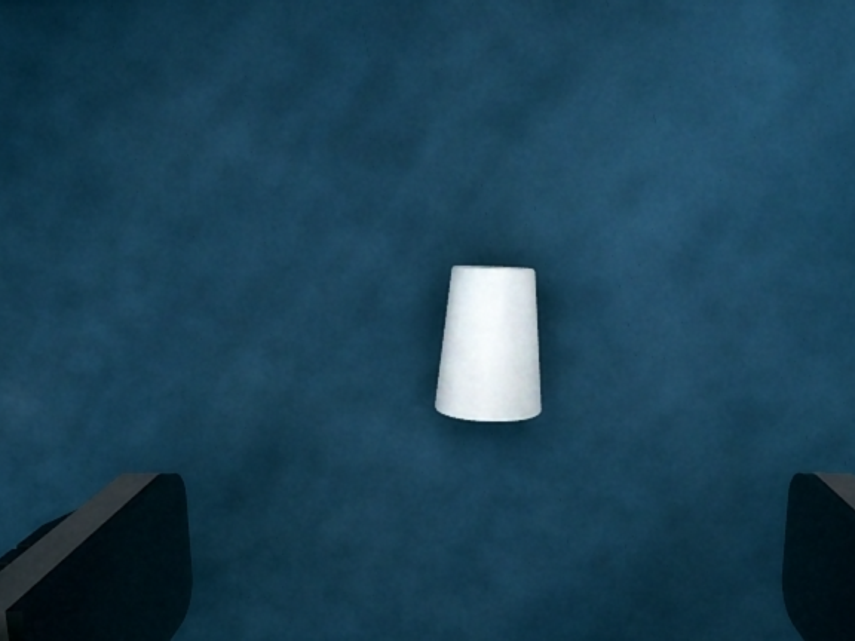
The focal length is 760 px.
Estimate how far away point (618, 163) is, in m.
0.146
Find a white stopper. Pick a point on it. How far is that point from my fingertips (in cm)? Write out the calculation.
Where the fingertips would meet: pixel (487, 517), depth ≈ 11.4 cm
White stopper: pixel (506, 355), depth ≈ 13.4 cm
Forward = object depth - fingertip depth = 13.4 - 11.4 = 2.0 cm
Right of the fingertips ≈ 0.3 cm
Down from the fingertips ≈ -2.4 cm
Distance = √(forward² + right² + down²) = √(2.0² + 0.3² + (-2.4)²) = 3.1 cm
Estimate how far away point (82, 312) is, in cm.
14.9
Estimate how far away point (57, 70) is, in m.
0.141
